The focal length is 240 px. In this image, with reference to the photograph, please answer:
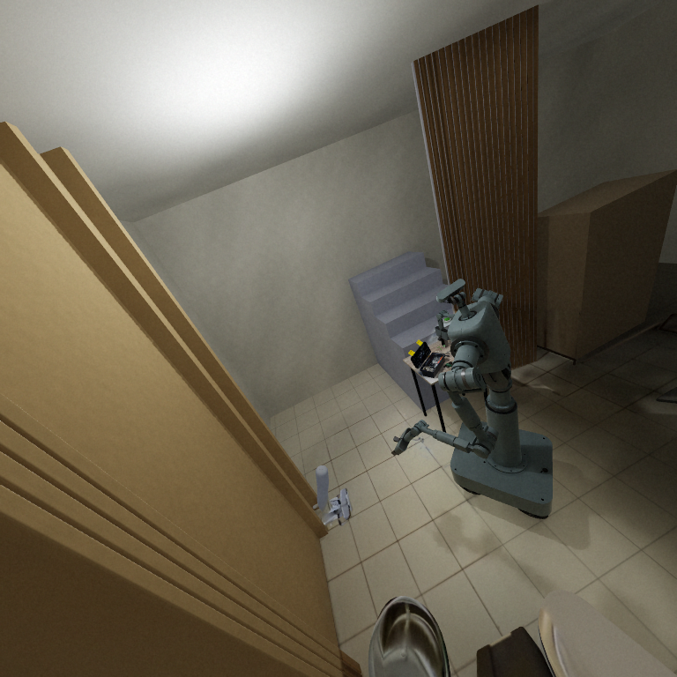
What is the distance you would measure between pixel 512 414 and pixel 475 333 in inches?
24.80

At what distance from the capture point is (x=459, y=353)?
110.4 centimetres

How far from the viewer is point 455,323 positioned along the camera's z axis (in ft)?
4.137

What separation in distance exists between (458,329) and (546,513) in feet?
4.194

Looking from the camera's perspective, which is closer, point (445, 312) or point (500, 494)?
point (500, 494)

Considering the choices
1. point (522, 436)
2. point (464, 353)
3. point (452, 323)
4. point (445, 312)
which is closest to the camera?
point (464, 353)

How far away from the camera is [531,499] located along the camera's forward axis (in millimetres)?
1414

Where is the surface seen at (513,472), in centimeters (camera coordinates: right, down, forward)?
(112.7, 86.0, 155.4)

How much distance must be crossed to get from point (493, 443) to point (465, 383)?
15.58 inches

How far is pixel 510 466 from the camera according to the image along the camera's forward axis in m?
1.575

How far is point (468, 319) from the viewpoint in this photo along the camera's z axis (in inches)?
47.56

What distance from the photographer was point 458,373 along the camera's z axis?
1.002 meters

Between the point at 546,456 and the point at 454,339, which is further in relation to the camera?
the point at 546,456

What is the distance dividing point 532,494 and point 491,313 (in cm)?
114.1

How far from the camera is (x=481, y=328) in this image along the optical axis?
1.118 metres

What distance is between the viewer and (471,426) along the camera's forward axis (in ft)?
3.592

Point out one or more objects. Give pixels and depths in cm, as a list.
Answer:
- black tool case (420,359): 202.4 cm

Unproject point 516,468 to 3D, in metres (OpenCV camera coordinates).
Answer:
(1.152, 0.843, 1.565)
